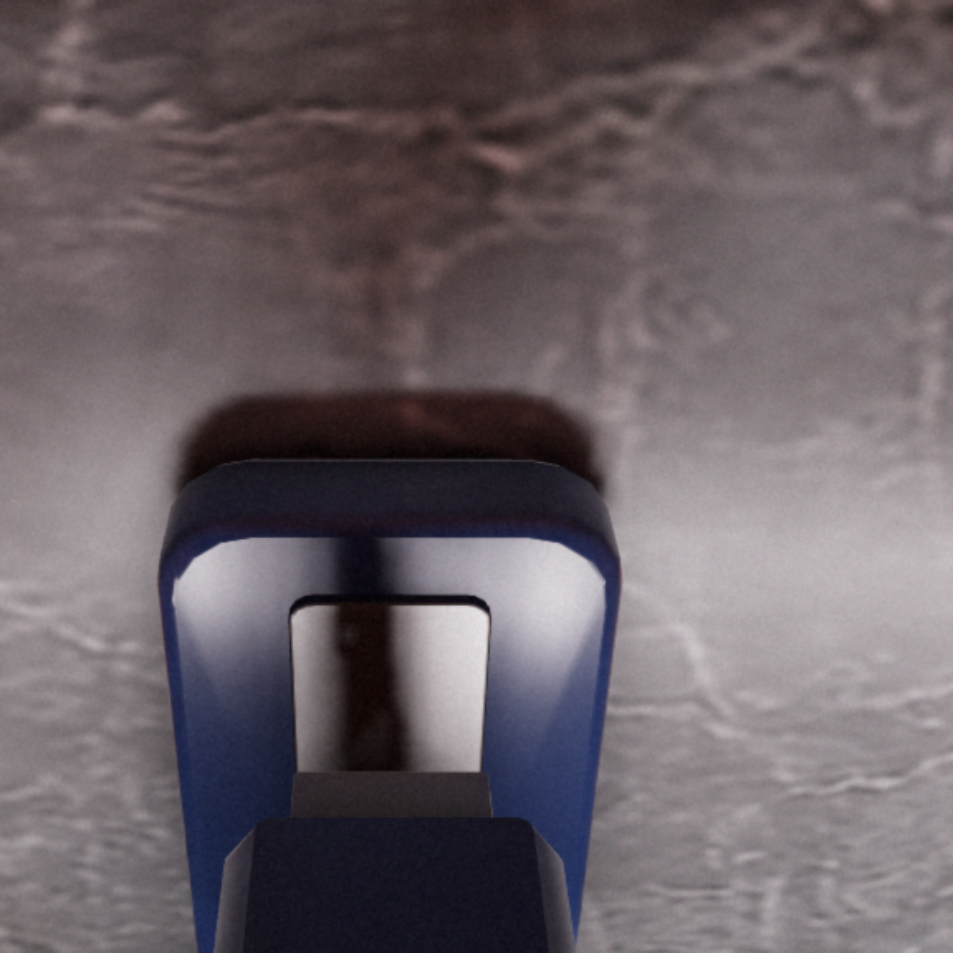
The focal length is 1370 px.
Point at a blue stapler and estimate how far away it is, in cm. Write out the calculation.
Location: (333, 603)
Endpoints: (170, 706), (607, 706)
Apparent span = 607 - 170 = 437 px
True span ≈ 3.6 cm
Depth = focal length × true span / apparent span = 1370 × 3.6 / 437 = 11.3 cm
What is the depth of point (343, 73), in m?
0.10
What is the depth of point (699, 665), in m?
0.12
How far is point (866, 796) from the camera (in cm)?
13.4
